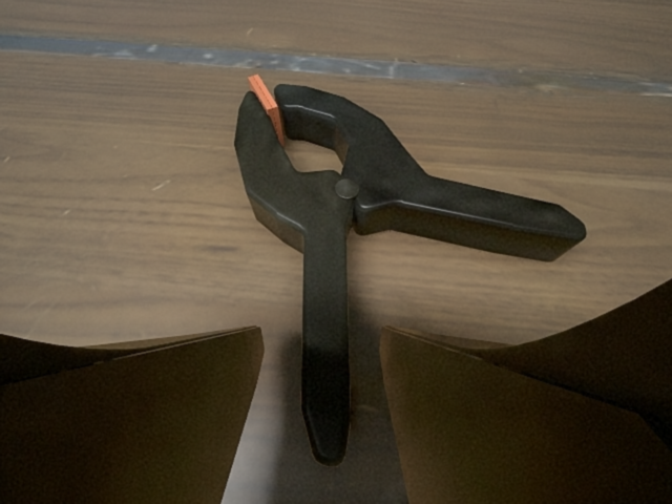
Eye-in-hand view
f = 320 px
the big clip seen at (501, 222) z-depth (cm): 12.4
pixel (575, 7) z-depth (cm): 23.6
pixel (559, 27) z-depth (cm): 22.4
